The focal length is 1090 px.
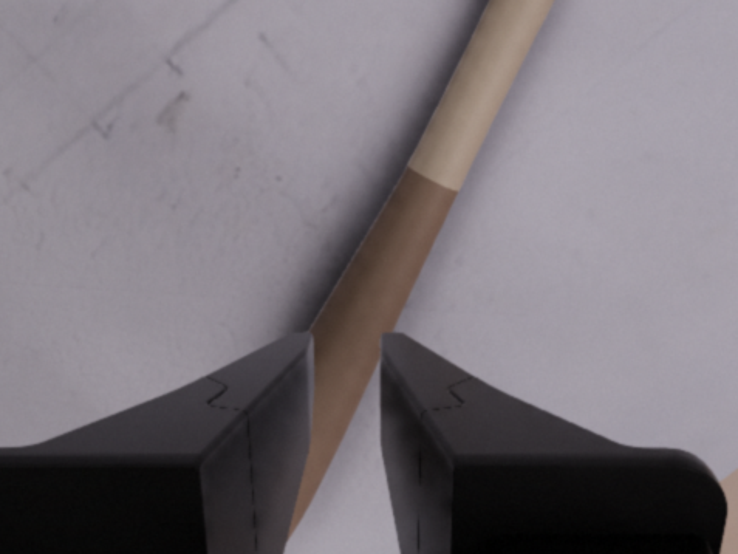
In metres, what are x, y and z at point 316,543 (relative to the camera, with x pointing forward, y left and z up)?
(0.314, 0.015, -0.077)

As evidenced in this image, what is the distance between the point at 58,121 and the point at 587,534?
0.19 m

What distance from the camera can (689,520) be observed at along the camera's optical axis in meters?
0.11

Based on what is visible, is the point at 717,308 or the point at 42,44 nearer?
the point at 42,44

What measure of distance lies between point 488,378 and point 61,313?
116mm

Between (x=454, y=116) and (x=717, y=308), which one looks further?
(x=717, y=308)

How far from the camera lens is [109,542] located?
11.6 cm

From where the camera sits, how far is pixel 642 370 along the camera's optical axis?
1.010 ft

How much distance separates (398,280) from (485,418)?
144 mm

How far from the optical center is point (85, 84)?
0.26m

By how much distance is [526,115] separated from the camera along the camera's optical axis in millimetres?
279

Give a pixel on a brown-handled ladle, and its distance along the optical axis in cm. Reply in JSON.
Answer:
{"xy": [446, 164], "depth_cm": 26.3}

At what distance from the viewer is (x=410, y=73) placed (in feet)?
0.89

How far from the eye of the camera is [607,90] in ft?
0.92

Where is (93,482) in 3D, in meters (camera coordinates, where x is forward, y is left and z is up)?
(0.112, 0.028, -0.021)

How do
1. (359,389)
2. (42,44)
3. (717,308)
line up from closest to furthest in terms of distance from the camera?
(42,44) < (359,389) < (717,308)

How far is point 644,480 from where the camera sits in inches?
4.40

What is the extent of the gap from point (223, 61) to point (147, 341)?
0.08m
